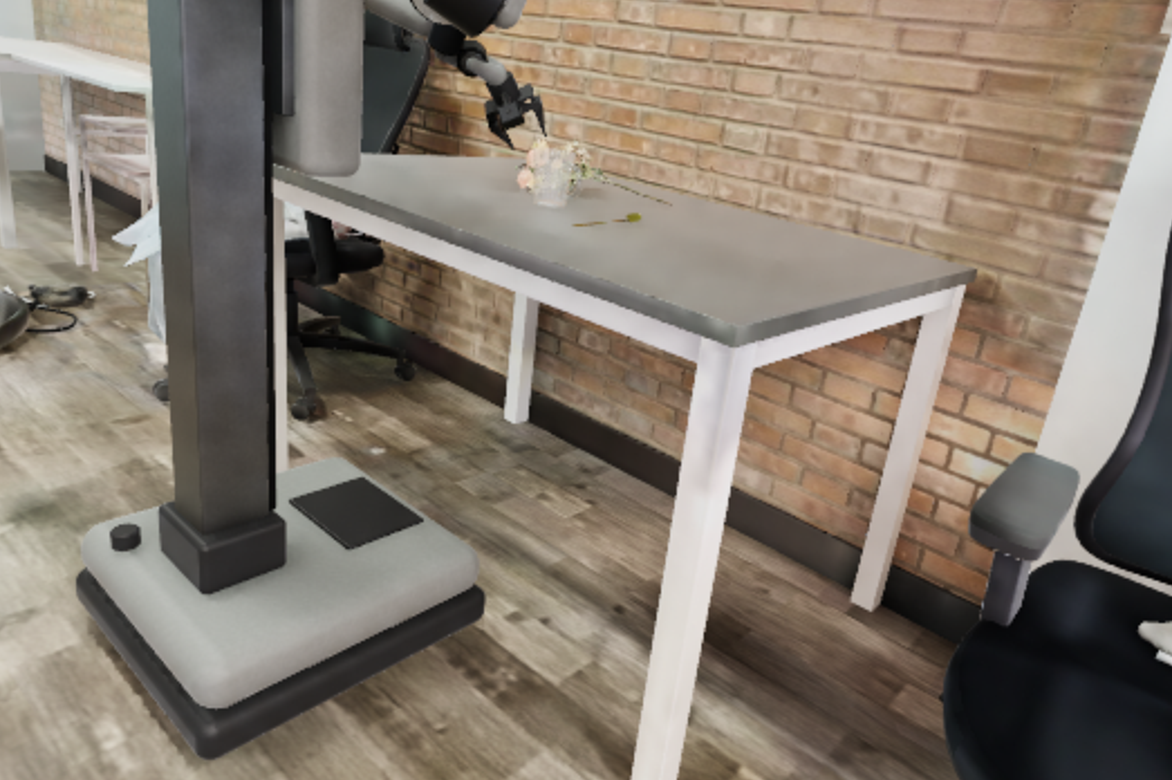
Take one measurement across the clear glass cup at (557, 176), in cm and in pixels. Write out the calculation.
Actual size ≈ 10.4 cm
Opposite edges: (557, 150), (557, 208)
Size in the image = 208 - 150 = 58 px
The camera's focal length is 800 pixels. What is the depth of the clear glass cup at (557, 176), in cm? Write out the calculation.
Depth = focal length * actual size / size in the image = 800 * 10.4 / 58 = 143.4 cm
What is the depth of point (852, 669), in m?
1.53
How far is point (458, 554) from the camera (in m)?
1.38
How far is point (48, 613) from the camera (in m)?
1.37
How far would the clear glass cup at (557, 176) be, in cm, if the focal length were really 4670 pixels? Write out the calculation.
Depth = focal length * actual size / size in the image = 4670 * 10.4 / 58 = 837.4 cm
